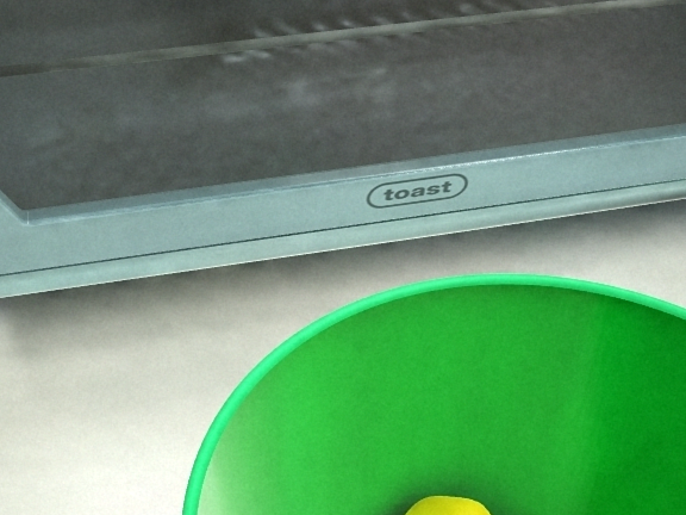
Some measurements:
- sensor-to-surface at (x=199, y=453) distance: 5.5 in.
- sensor-to-surface at (x=244, y=244) distance: 14.1 in.
- sensor-to-surface at (x=519, y=283) distance: 6.4 in.
- sensor-to-surface at (x=167, y=212) distance: 13.3 in.
- sensor-to-surface at (x=335, y=197) distance: 13.8 in.
- sensor-to-surface at (x=266, y=192) distance: 13.5 in.
- camera-to-surface at (x=280, y=197) distance: 13.6 in.
- the surface at (x=519, y=283) ↔ the surface at (x=167, y=212) distance: 7.3 in.
